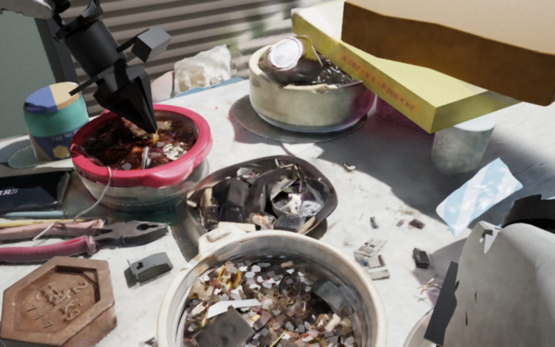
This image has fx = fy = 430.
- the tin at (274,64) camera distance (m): 0.670
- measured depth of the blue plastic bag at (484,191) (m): 0.455
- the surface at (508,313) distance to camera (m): 0.125
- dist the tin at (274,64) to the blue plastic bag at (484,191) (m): 0.365
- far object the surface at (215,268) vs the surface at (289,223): surface at (289,223)
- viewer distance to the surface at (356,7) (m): 0.623
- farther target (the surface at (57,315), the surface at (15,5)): surface at (15,5)
